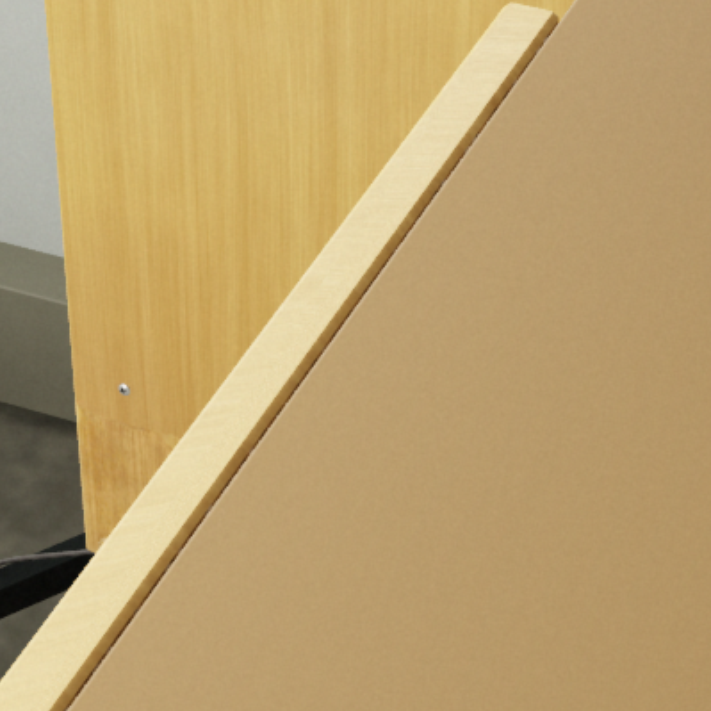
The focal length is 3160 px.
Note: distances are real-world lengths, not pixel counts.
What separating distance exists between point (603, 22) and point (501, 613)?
0.265 m

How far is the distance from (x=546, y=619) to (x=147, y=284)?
3.379 ft

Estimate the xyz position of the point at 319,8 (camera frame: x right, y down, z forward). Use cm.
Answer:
(-1.8, -17.4, 158.4)

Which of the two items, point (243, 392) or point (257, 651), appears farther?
point (243, 392)

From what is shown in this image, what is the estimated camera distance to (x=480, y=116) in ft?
3.009

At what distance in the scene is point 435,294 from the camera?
846 millimetres

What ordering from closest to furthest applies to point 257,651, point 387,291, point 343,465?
point 257,651 → point 343,465 → point 387,291

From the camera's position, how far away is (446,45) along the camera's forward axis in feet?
5.109

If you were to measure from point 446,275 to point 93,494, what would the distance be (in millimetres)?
1050

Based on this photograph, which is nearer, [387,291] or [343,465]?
[343,465]

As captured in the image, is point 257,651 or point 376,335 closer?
point 257,651

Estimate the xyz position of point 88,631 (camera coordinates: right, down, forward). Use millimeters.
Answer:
(-63, 65, 745)

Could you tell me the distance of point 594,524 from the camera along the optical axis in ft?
2.534

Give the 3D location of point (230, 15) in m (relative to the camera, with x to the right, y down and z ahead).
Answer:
(-0.064, -0.174, 1.616)

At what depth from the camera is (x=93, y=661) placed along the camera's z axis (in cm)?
73.9

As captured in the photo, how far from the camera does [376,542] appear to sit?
767 mm

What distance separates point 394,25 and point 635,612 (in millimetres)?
850

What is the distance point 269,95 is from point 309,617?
909 mm

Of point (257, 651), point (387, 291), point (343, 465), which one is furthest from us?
point (387, 291)

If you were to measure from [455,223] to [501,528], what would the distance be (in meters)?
0.128

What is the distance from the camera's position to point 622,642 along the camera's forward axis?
2.426ft

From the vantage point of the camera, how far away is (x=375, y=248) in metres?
0.866

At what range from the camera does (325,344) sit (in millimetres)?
835
